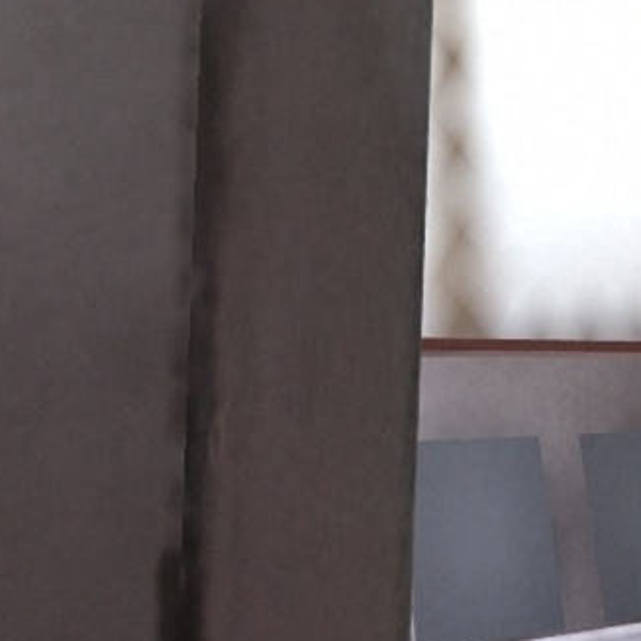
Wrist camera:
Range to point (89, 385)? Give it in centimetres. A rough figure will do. Roughly 10 cm.
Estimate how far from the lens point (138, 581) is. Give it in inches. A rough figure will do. Roughly 4 in.
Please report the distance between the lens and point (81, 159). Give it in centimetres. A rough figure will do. Roughly 10 cm.
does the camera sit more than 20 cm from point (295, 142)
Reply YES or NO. NO.
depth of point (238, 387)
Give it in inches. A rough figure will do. Roughly 4 in.
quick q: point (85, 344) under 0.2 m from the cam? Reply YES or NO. YES.
